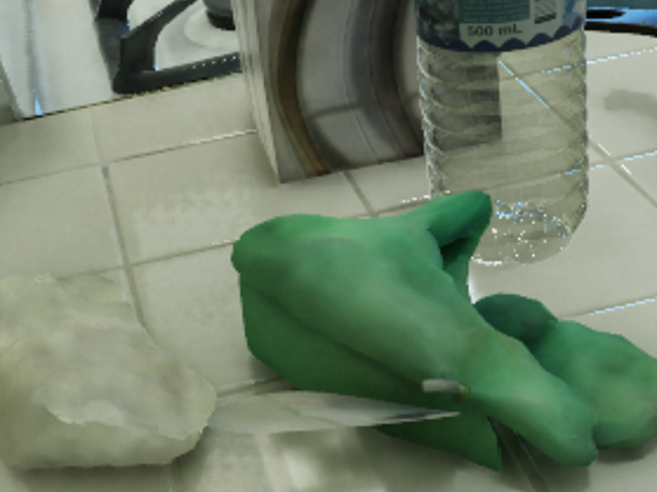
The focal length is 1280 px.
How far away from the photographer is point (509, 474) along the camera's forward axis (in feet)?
1.341

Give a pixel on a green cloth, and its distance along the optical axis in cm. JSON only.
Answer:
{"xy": [380, 342], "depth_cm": 41.1}

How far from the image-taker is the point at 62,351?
45.8 centimetres

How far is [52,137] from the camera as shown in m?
0.685

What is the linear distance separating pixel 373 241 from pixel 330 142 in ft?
0.480

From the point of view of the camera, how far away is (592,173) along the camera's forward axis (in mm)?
581

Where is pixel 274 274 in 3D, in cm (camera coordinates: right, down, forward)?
(-1.9, 1.0, 44.9)

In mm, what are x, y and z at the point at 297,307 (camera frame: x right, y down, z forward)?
(-10, 21, 435)

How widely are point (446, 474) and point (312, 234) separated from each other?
0.340 ft

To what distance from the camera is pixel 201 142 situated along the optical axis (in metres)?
0.659

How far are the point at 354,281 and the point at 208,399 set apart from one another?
0.234ft

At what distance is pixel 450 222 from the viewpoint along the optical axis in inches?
18.59

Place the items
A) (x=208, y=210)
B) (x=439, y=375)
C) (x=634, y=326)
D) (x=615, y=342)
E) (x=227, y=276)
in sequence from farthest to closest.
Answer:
(x=208, y=210) > (x=227, y=276) > (x=634, y=326) > (x=615, y=342) > (x=439, y=375)

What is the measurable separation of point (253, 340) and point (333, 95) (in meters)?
0.158

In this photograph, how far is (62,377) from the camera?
436mm

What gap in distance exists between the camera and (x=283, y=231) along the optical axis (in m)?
0.464

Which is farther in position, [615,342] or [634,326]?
[634,326]

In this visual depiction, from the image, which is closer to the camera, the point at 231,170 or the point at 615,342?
the point at 615,342
